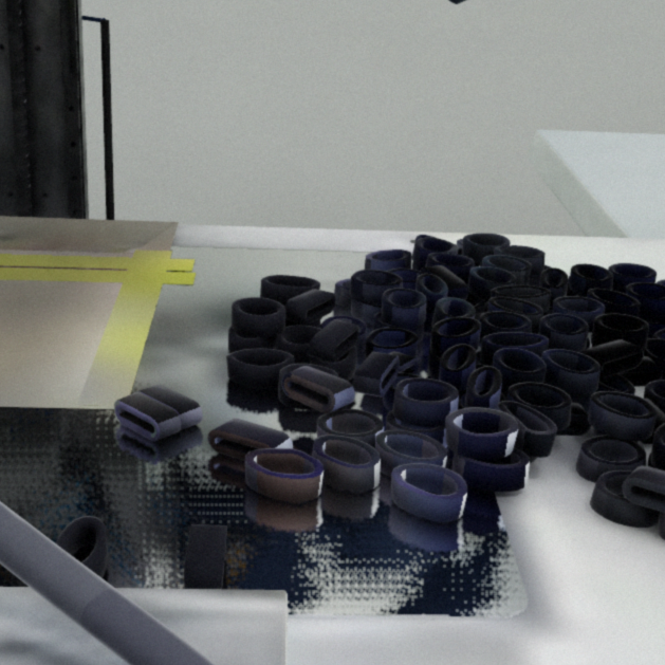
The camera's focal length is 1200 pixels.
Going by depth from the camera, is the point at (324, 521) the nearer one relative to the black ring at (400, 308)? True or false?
true
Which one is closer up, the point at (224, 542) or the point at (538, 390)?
Between the point at (538, 390) and the point at (224, 542), the nearer to the camera turns out to be the point at (224, 542).
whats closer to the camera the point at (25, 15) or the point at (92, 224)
Between the point at (25, 15) and the point at (92, 224), the one closer to the camera is the point at (92, 224).
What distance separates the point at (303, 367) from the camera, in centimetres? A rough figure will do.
Seen from the camera, the point at (303, 367) lies at a depth of 63 centimetres.
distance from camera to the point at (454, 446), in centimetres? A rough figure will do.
Seen from the camera, the point at (454, 446) lies at a depth of 57 centimetres.
